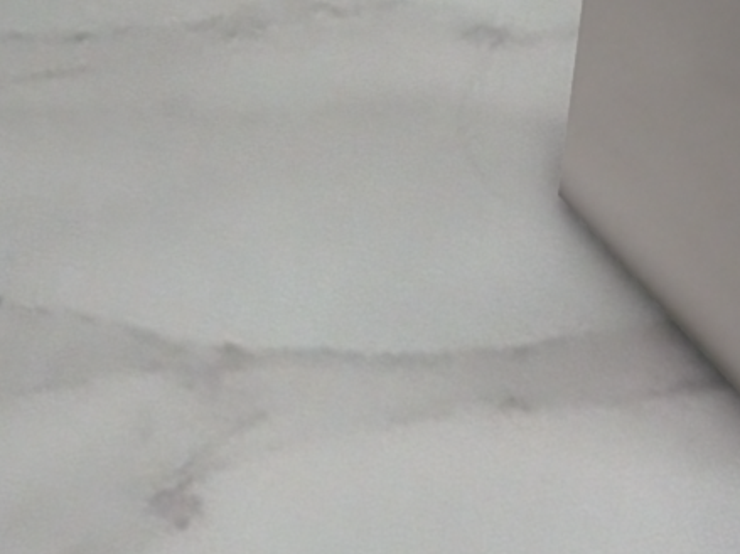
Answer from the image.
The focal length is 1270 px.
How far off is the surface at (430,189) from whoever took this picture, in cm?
Roughly 48.3cm

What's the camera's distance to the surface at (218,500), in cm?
Roughly 42.2cm

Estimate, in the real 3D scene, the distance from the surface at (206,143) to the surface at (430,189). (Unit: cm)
Roughly 9.0cm

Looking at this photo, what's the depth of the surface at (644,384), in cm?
Roughly 43.4cm

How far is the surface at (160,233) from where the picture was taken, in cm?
Roughly 47.9cm

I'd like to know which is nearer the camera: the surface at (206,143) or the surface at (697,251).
The surface at (697,251)

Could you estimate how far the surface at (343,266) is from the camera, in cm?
Roughly 46.7cm

